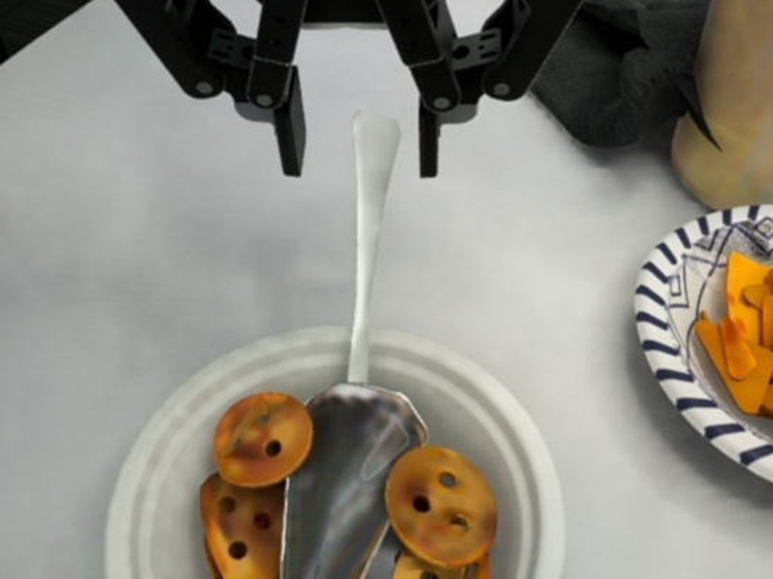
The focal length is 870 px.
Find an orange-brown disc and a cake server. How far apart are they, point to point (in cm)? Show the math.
Orange-brown disc: pixel (406, 485), depth ~ 29.3 cm
Cake server: pixel (350, 443), depth ~ 31.3 cm
Gap in the image plane ~ 2.0 cm
Depth gap = 31.3 - 29.3 = 2.0 cm
Total distance = sqrt(gap in the image plane**2 + depth gap**2) = sqrt(2.0**2 + 2.0**2) = 2.8 cm
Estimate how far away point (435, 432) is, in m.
0.326
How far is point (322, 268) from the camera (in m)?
0.432
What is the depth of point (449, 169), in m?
0.478
